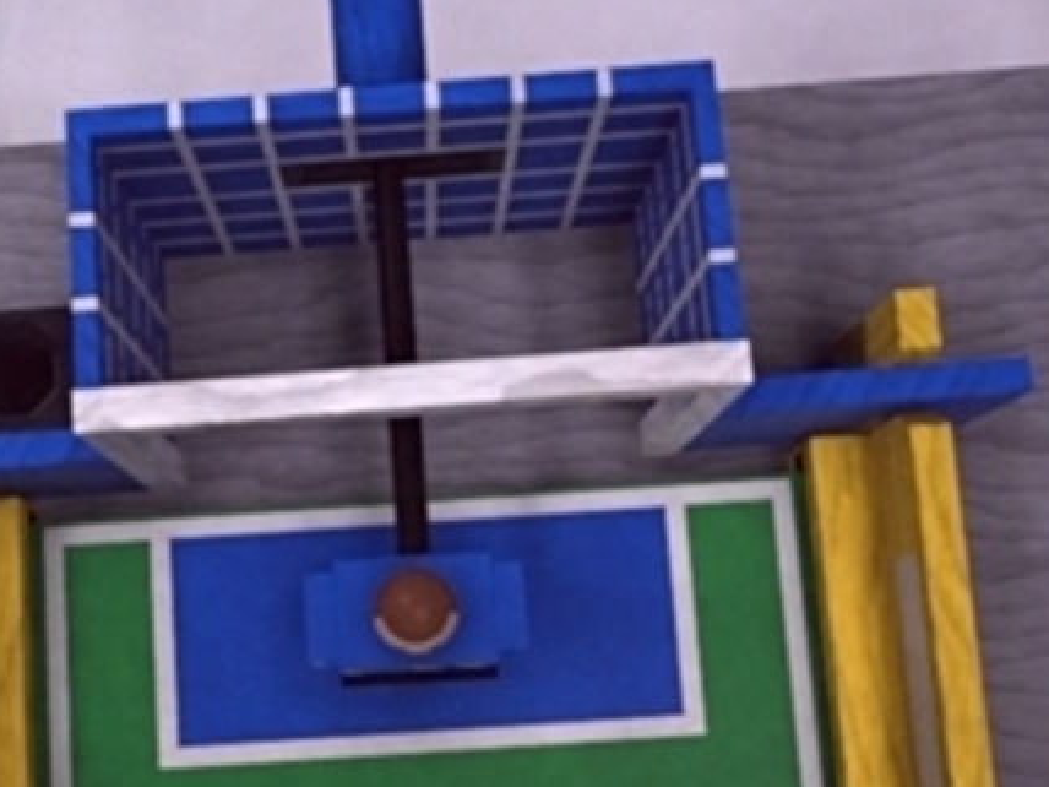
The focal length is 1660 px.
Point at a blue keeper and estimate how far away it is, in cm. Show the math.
Position in the image: (462, 599)
Opposite edges: (304, 626), (526, 613)
Span in the image = √((526 − 304)² + (626 − 613)²) = 222 px
True span ≈ 3.2 cm
Depth = focal length × true span / span in the image = 1660 × 3.2 / 222 = 23.9 cm
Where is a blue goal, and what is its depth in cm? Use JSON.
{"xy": [30, 400], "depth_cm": 29.0}
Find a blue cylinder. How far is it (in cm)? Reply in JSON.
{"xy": [359, 23], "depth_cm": 25.4}
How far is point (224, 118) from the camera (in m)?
0.231
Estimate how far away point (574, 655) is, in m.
0.275
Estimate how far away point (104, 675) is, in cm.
27.6
